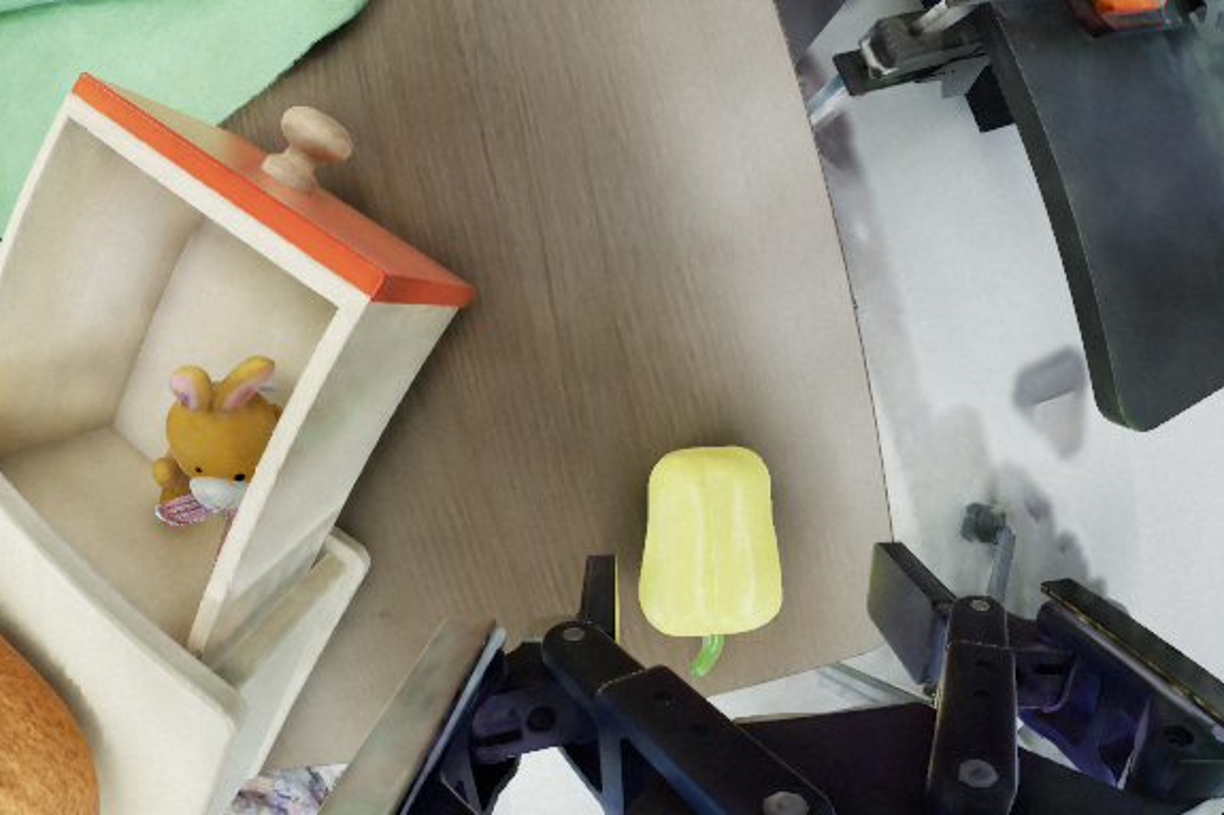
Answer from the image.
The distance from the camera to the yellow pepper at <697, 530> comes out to 19.0cm.
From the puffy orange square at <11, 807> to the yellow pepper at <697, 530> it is 19.7cm.
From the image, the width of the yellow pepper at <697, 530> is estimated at 4.2cm.
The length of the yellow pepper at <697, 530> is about 7.3cm.
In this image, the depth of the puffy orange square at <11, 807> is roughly 7.5cm.
